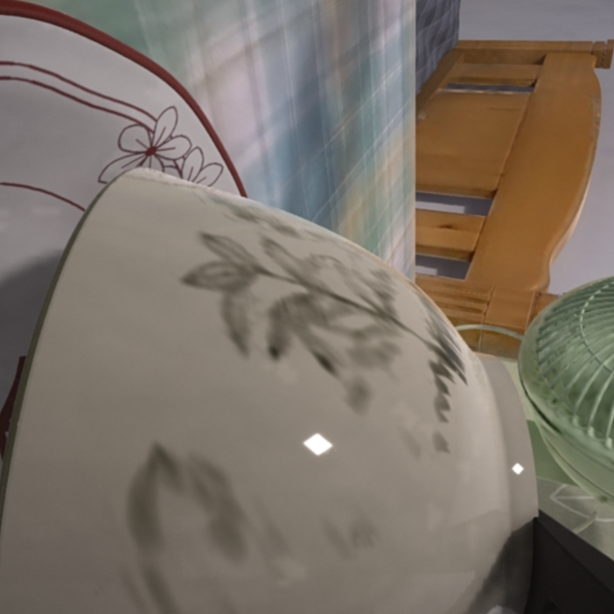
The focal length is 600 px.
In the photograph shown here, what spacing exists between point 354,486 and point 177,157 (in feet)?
0.35

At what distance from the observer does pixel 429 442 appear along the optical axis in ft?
0.29

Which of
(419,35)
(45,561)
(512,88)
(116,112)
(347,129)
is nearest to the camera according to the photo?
(45,561)

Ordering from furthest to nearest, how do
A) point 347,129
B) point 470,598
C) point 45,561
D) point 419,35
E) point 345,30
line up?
1. point 419,35
2. point 347,129
3. point 345,30
4. point 470,598
5. point 45,561

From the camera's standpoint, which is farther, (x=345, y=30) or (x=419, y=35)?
(x=419, y=35)

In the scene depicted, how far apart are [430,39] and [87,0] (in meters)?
1.18

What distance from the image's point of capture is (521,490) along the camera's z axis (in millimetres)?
101

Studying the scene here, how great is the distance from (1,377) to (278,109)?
0.17 m

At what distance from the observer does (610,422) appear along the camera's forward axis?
32.0 centimetres

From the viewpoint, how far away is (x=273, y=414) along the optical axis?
0.08 metres

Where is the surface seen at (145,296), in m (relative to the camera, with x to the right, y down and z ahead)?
(-0.022, -0.001, 0.081)

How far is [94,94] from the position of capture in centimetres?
12.6

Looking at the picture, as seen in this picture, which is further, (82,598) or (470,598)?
(470,598)

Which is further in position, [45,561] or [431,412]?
[431,412]

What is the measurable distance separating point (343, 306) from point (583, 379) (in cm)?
34.2

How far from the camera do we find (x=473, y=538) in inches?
3.53

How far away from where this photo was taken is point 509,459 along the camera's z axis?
4.05 inches

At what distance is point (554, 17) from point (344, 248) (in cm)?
188.5

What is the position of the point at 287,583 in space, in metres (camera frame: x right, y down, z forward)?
(-0.002, 0.034, 0.074)

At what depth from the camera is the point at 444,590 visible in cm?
8.5

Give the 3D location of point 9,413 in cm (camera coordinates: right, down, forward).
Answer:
(-7.4, 2.6, 15.0)

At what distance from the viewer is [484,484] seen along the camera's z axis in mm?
94

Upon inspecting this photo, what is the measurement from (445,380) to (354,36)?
0.924ft
